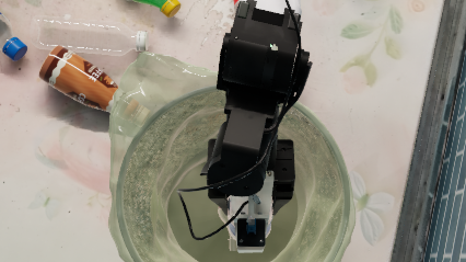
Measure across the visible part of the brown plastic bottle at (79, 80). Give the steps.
Real size ≈ 5.7 cm
Opposite edges: (70, 97), (90, 63)
Size in pixels = √((90 − 70)² + (97 − 63)²) = 39 px
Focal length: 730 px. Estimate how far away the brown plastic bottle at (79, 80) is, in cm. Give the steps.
Depth = focal length × real size ÷ size in pixels = 730 × 5.7 ÷ 39 = 106.7 cm
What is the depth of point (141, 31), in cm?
108.6
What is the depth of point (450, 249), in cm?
100.7
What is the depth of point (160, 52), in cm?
111.5
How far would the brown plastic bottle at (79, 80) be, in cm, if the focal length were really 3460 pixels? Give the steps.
Depth = focal length × real size ÷ size in pixels = 3460 × 5.7 ÷ 39 = 505.7 cm
